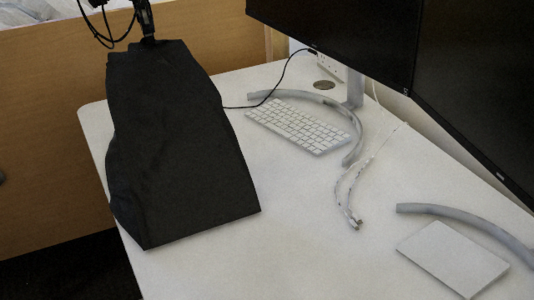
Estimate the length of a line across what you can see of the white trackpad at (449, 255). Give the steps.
Actual size ~ 15.9 cm
Edges: (417, 232), (490, 284)
Apparent size = sqrt((490 - 417)**2 + (284 - 232)**2) = 90 px
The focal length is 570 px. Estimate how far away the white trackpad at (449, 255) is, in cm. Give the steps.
Depth = focal length * actual size / apparent size = 570 * 15.9 / 90 = 100.7 cm
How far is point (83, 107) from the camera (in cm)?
157.3
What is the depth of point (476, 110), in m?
0.916
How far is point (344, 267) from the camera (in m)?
1.009
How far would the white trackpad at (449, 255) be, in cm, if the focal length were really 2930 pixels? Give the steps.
Depth = focal length * actual size / apparent size = 2930 * 15.9 / 90 = 517.6 cm
